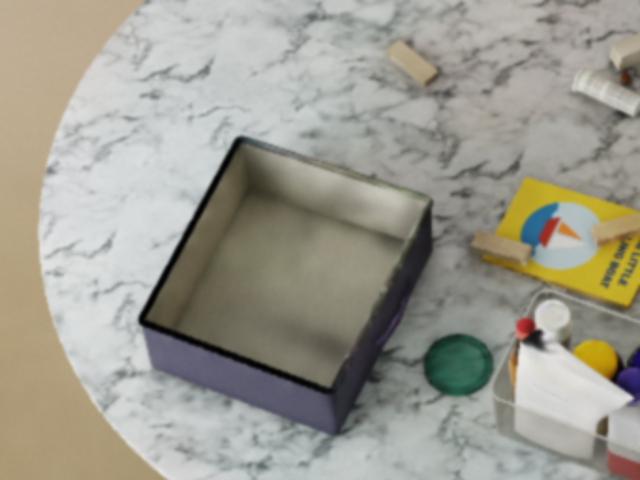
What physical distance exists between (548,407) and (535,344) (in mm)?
128

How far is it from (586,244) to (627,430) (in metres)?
0.354

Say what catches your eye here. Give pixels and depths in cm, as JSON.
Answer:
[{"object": "yellow rectangular slab", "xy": [594, 270], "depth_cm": 368.6}, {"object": "open box", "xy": [331, 295], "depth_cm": 369.8}, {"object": "green round lid", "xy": [449, 374], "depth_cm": 362.2}]

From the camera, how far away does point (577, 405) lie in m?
3.412

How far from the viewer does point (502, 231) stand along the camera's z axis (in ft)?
12.228

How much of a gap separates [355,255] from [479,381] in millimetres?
246

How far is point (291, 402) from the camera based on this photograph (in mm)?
3559

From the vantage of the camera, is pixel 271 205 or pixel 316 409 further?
pixel 271 205

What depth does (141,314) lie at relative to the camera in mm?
3568

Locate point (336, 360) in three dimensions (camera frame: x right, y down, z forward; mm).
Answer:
(21, 152, 3645)

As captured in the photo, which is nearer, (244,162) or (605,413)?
(605,413)

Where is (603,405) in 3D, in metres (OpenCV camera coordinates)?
(0.330, 0.193, 3.378)

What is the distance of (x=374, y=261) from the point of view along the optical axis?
372.1 cm

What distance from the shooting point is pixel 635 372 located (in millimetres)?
3394

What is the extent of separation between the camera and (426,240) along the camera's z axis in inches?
144.81

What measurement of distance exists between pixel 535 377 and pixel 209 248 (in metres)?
0.526

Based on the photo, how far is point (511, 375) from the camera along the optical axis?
352.9 centimetres
